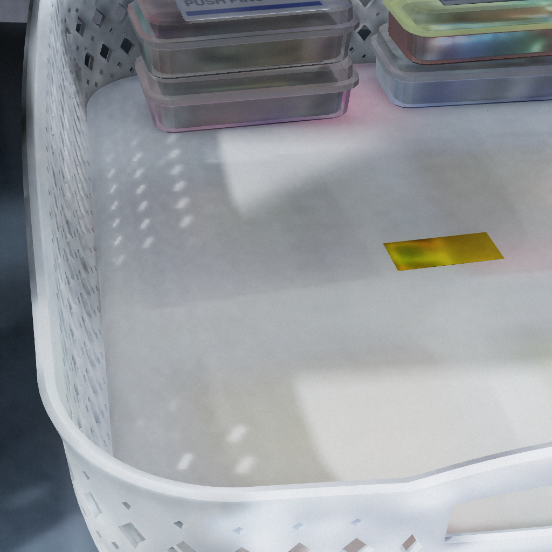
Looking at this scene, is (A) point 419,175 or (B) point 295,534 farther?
(A) point 419,175

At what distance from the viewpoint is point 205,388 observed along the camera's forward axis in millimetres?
321

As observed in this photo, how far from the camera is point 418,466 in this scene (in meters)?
0.298

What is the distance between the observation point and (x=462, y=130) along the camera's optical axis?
0.456 meters

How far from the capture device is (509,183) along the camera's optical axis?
0.422 m

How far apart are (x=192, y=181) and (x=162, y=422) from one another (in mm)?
133

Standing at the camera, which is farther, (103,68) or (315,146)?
(103,68)

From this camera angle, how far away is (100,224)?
389mm

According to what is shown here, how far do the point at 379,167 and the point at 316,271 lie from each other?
0.253ft

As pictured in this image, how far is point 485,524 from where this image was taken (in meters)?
0.282

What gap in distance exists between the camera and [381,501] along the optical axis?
20.1 centimetres

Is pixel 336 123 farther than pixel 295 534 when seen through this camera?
Yes

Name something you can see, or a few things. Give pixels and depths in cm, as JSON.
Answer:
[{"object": "clear pin box", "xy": [319, 99], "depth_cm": 45.1}]

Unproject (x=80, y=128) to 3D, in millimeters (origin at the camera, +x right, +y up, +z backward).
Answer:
(-78, 59, -424)

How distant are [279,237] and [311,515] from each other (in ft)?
0.631

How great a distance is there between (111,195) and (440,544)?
22.8 cm

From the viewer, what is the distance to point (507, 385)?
0.327m

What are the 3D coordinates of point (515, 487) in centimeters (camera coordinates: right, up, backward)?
(4.6, -4.0, -20.3)
